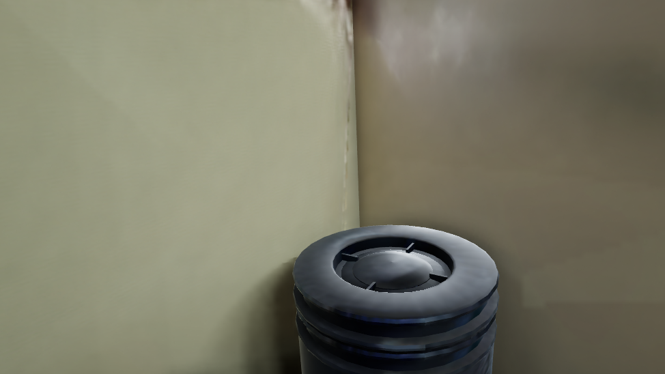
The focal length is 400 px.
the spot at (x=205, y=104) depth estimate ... 8.9 inches.
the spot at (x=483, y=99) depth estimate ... 8.9 inches.
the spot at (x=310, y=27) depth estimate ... 10.3 inches.
